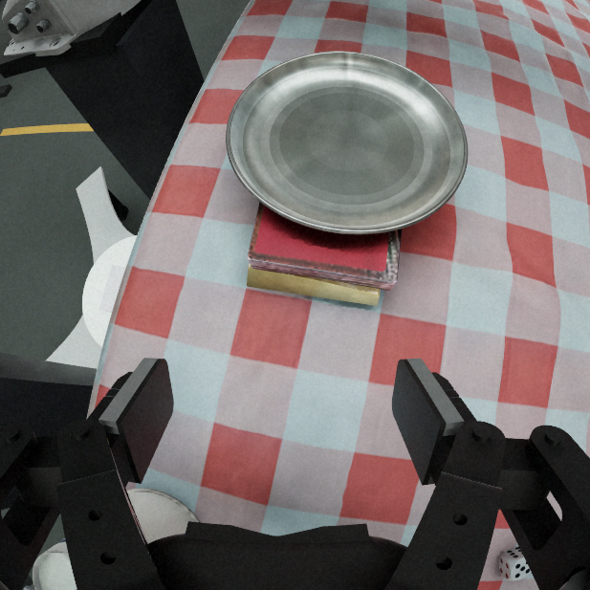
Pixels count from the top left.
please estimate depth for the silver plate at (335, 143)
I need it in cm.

19.5

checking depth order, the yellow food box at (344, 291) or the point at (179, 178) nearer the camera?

yellow food box at (344, 291)

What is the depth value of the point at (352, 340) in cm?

19.9

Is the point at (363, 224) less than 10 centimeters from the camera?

no

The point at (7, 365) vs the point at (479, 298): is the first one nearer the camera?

no

